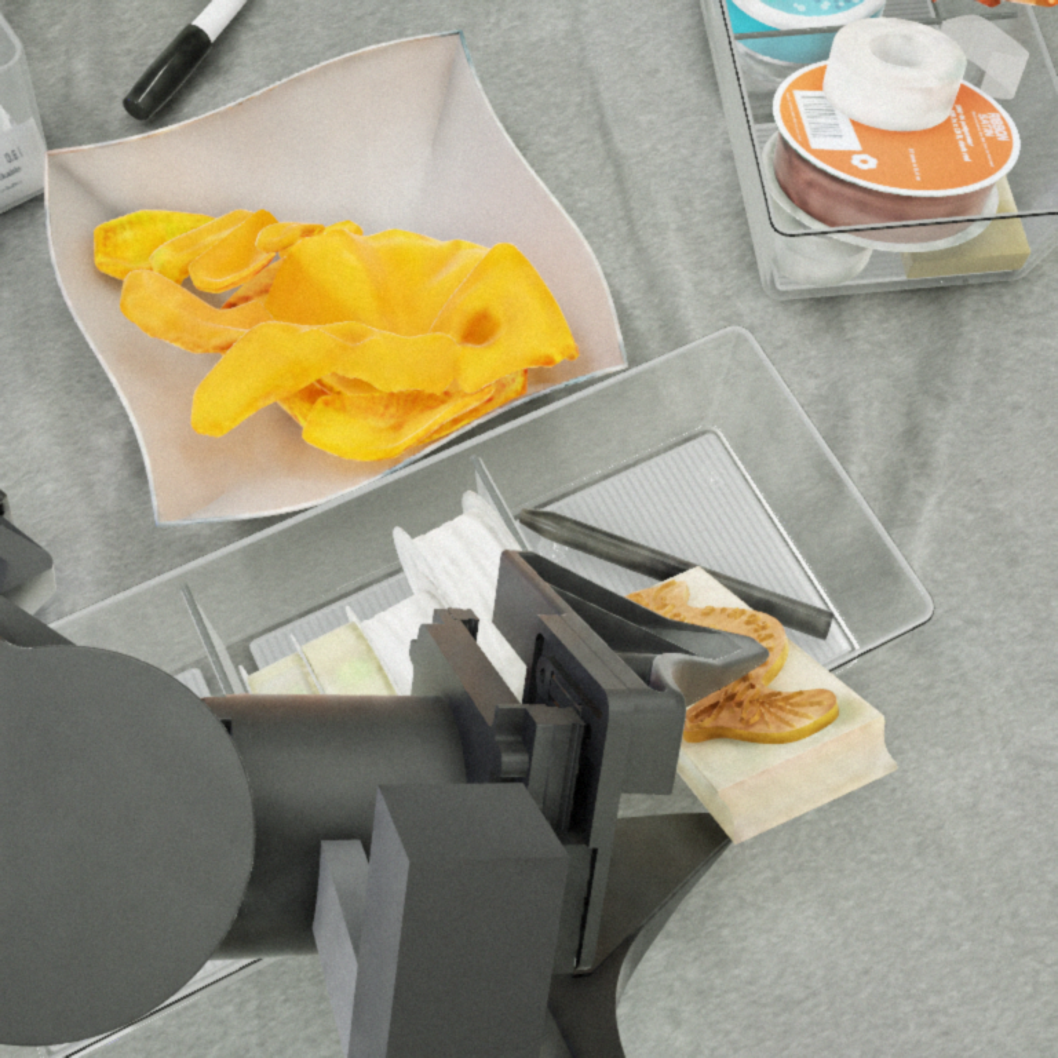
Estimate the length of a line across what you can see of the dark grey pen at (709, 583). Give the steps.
Physical size: about 12.1 cm
Edges: (519, 515), (830, 627)
Apparent size = sqrt((830 - 519)^2 + (627 - 515)^2) = 331 px
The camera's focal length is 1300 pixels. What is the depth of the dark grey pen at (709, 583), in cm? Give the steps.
Depth = focal length * physical size / apparent size = 1300 * 12.1 / 331 = 47.5 cm
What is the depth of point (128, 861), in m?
0.19
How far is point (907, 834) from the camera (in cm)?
45.6
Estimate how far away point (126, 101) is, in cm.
57.4
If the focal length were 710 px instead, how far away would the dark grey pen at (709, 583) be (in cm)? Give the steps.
Depth = focal length * physical size / apparent size = 710 * 12.1 / 331 = 26.0 cm
